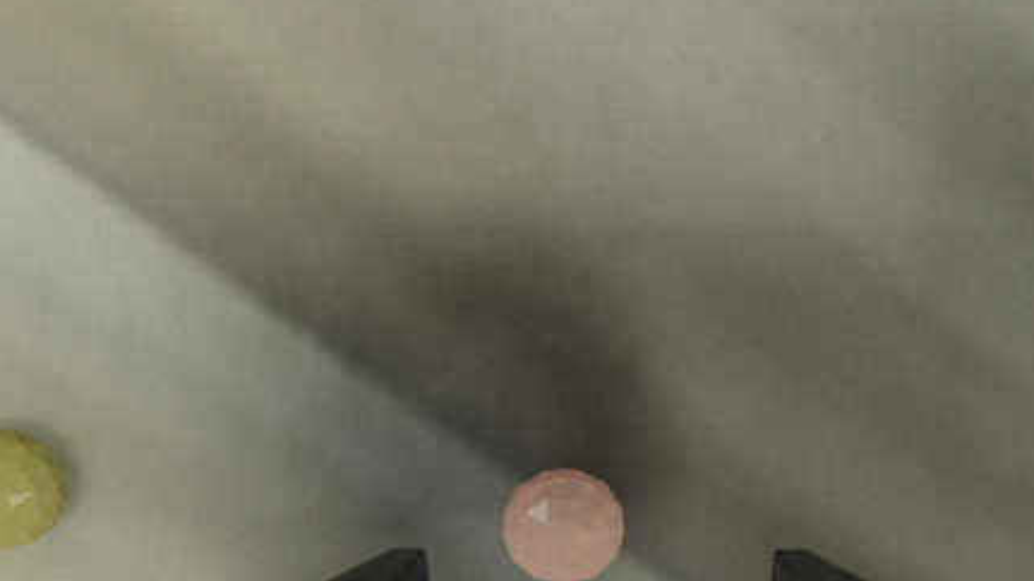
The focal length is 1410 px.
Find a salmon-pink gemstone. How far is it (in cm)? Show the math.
Pixel: (555, 548)
Opposite edges: (503, 526), (623, 526)
Apparent size = 623 - 503 = 120 px
Actual size ≈ 1.1 cm
Depth = focal length × actual size / apparent size = 1410 × 1.1 / 120 = 12.9 cm
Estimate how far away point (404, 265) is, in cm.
12.4
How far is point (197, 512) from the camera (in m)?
0.131
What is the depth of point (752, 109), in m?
0.120
